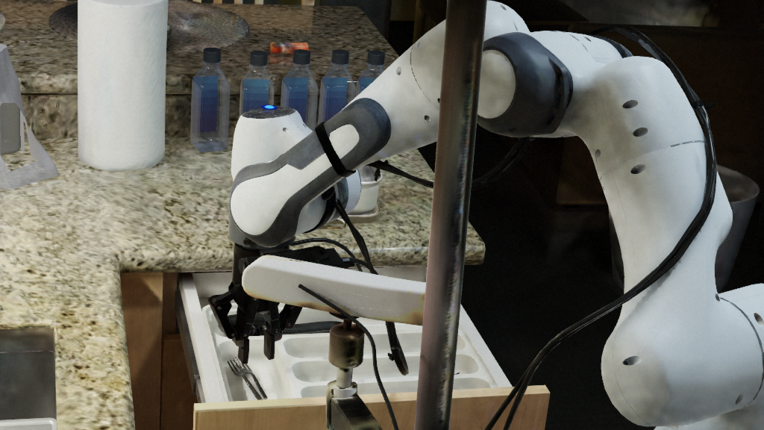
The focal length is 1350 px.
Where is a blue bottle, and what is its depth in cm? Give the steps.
Position in the image: (213, 122)
Edge pixels: (208, 152), (212, 62)
Apparent size = sqrt((212 - 208)^2 + (152 - 62)^2) = 90 px
Actual size ≈ 15.7 cm
Distance = focal length * actual size / apparent size = 1350 * 15.7 / 90 = 235.5 cm
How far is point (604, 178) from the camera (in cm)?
131.4
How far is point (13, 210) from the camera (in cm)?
207.4
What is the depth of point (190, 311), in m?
1.965
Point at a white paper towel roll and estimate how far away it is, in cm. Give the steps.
Position in the image: (136, 115)
Edge pixels: (77, 85), (165, 85)
Apparent size = 165 - 77 = 88 px
Actual size ≈ 14.3 cm
Distance = focal length * actual size / apparent size = 1350 * 14.3 / 88 = 219.4 cm
